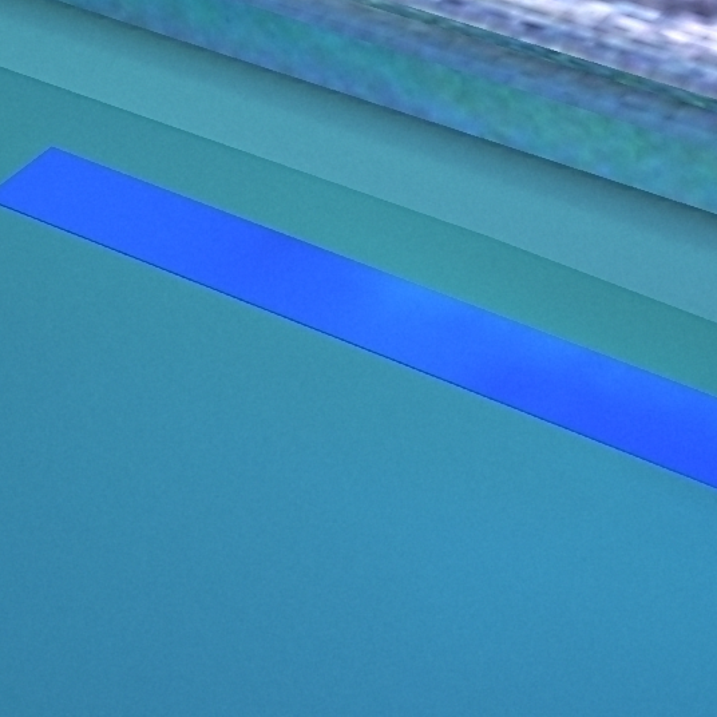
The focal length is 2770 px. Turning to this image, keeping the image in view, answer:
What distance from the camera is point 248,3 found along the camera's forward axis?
13.27 inches

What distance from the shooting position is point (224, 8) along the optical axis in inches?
13.38

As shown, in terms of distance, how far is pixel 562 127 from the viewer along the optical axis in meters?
0.320

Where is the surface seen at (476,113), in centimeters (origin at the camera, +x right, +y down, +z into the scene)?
(1.4, -2.9, 32.6)

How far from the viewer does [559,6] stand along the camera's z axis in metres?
0.328

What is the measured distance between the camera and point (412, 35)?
1.079 feet

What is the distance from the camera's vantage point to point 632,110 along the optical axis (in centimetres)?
31.5

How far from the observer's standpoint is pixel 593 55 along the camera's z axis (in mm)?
320

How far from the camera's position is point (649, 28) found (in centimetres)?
32.4

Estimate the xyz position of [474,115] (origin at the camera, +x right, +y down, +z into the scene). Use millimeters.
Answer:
(14, -29, 326)

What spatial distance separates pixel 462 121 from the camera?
32.8cm

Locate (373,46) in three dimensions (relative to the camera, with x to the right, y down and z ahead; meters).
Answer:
(0.002, -0.037, 0.329)
